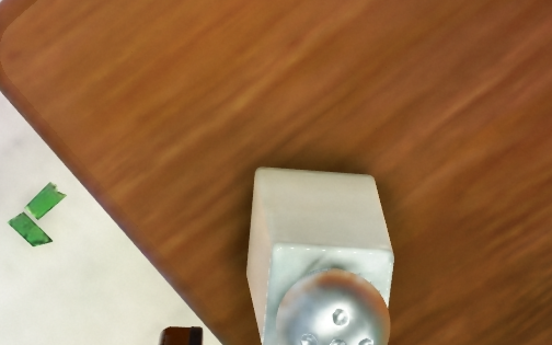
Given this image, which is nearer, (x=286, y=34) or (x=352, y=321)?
(x=352, y=321)

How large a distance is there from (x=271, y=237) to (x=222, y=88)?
0.06m

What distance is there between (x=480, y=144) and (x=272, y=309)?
0.09m

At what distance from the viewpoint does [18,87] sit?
0.858 feet

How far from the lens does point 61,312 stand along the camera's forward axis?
1100 mm

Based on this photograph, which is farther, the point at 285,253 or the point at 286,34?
the point at 286,34

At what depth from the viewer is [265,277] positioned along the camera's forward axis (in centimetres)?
22.7

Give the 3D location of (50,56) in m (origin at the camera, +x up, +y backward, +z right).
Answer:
(0.033, -0.260, -0.064)

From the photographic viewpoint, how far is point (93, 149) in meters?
0.27

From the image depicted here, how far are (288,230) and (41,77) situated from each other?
0.292 ft

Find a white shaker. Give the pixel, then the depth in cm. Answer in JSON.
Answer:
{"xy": [310, 305], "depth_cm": 20.2}

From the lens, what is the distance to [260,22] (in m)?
0.26

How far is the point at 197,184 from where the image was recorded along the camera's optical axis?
0.892 ft

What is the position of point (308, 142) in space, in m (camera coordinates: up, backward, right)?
(0.009, -0.270, 0.009)

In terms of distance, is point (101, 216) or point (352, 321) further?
point (101, 216)

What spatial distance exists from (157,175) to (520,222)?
0.11 metres

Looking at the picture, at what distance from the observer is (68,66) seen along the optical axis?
261mm

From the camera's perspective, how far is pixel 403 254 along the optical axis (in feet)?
0.92
